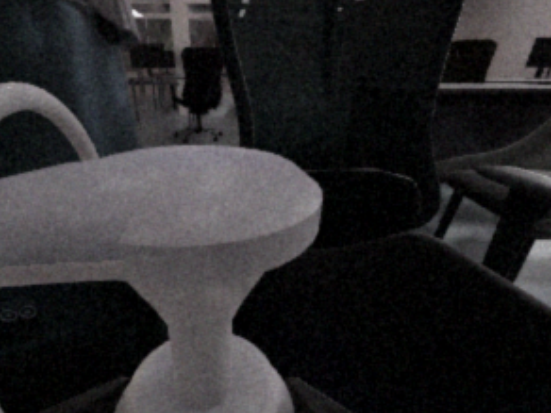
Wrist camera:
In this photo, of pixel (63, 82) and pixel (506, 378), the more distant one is pixel (506, 378).
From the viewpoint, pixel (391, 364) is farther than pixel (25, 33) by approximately 15.2 centimetres.
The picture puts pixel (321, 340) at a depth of 44.7 centimetres.
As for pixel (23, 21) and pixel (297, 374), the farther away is pixel (297, 374).
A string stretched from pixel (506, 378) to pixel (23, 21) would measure 70.8 centimetres.
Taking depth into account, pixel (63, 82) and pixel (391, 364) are 55.0 centimetres apart.
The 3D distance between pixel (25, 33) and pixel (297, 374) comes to 48.8 centimetres.
